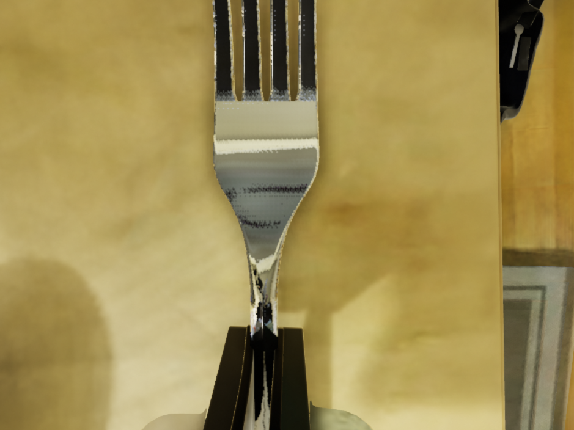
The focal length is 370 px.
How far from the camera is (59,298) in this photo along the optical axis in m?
0.119

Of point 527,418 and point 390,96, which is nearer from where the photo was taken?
point 390,96

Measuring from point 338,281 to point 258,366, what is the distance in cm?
4.5

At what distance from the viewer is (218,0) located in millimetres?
80

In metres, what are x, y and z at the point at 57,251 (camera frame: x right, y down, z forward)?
(-0.073, 0.012, 0.118)

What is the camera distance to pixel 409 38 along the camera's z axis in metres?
0.114

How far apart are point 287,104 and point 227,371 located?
63 mm

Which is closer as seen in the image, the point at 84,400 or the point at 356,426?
the point at 356,426

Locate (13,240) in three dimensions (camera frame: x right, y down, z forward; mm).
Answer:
(-87, 8, 117)

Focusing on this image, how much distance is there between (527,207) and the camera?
1061 mm

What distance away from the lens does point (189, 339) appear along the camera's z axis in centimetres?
12.2

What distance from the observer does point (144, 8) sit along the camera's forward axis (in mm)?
110

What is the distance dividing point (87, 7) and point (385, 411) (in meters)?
0.159

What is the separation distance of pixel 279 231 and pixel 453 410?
0.095m

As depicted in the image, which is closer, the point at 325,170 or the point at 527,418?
the point at 325,170

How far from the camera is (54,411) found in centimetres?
12.3

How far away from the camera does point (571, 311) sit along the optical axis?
3.586ft

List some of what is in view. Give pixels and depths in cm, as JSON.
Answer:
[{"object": "silver fork", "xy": [258, 138], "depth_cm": 9.3}]
